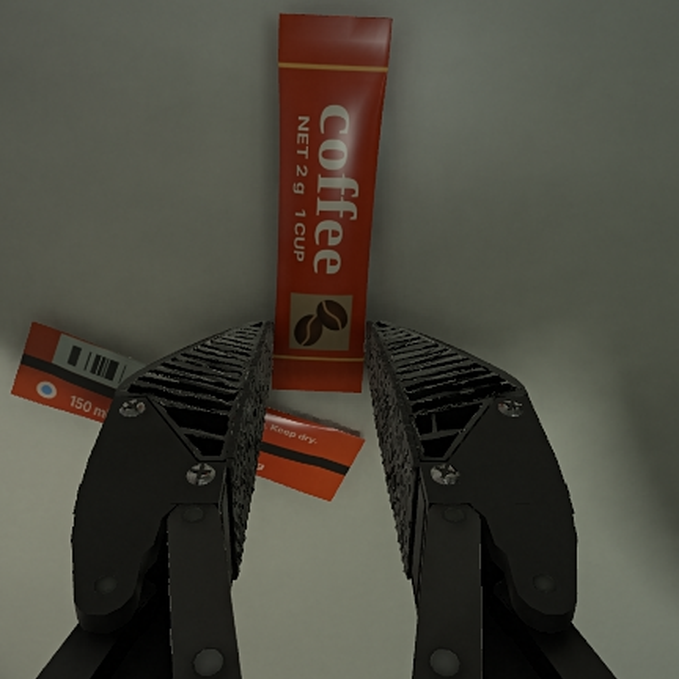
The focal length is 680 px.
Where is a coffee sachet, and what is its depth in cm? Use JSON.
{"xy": [335, 162], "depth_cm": 16.0}
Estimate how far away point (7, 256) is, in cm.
17.6
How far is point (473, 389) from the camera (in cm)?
13.7
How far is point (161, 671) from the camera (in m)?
0.090
